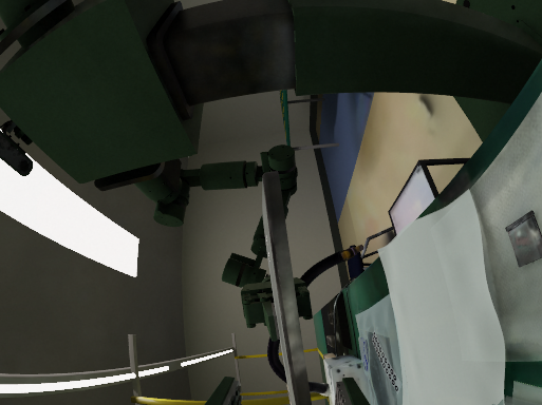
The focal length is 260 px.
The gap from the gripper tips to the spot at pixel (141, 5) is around 38.9 cm.
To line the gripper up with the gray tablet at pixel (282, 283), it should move 0.3 cm to the left and 5.4 cm up.
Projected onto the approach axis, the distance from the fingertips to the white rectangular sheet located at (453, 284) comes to 9.3 cm.
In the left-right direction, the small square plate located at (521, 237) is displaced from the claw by 14.1 cm to the right.
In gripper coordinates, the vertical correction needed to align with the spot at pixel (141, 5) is 34.1 cm up.
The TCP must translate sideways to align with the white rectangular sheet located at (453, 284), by 14.1 cm to the right.
